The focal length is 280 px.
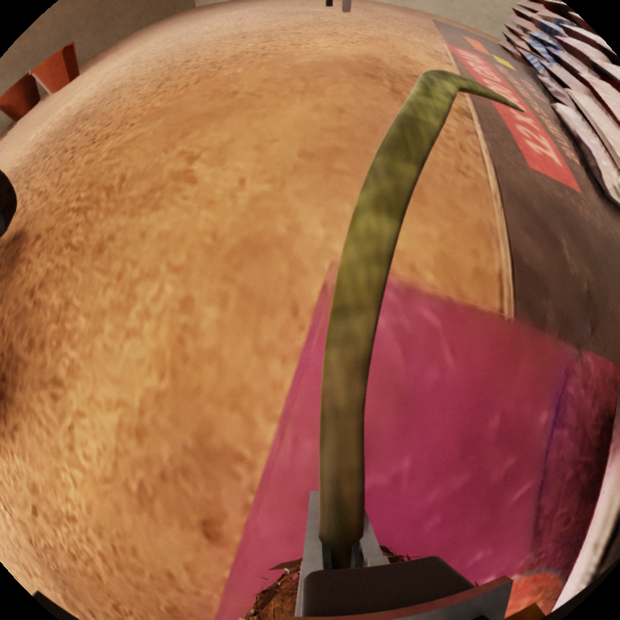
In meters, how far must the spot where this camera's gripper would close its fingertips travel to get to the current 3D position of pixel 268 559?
0.095

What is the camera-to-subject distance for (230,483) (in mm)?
154

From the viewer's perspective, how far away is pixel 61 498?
5.22 inches

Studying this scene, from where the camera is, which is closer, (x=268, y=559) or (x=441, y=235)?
(x=268, y=559)

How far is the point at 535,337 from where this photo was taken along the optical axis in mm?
187

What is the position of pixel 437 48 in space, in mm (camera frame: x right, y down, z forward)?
(381, -777, 488)

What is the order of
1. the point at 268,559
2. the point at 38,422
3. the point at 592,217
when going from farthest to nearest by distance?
the point at 592,217, the point at 38,422, the point at 268,559

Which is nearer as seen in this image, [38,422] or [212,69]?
[38,422]

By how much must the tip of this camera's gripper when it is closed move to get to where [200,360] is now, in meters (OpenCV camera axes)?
(-0.089, -0.052, 0.079)

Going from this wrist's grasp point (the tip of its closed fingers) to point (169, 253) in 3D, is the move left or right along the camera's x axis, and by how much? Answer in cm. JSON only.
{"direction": "left", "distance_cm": 13.4}

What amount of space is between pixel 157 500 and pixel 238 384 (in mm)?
113

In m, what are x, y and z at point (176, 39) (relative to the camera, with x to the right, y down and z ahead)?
(-0.491, -0.996, 0.568)

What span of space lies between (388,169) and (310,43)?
668 mm

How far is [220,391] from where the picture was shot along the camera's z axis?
0.578 feet

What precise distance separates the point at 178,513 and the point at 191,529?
15 mm

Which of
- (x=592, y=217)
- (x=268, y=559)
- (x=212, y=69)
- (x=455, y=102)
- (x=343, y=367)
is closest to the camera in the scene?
(x=343, y=367)

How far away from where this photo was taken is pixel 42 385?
16.9 cm

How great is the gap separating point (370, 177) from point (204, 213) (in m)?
0.183

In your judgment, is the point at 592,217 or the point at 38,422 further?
the point at 592,217

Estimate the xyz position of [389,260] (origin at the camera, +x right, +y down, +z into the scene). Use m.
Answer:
(0.029, -0.018, 0.095)

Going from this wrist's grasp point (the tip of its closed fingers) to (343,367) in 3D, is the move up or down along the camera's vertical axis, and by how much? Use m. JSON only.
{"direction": "up", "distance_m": 0.069}

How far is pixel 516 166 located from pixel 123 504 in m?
0.573

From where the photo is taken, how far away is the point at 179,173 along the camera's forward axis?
0.252 metres

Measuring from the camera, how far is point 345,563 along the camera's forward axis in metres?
0.069

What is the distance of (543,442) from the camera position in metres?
0.154

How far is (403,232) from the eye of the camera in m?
0.222

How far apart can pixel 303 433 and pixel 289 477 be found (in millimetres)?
32
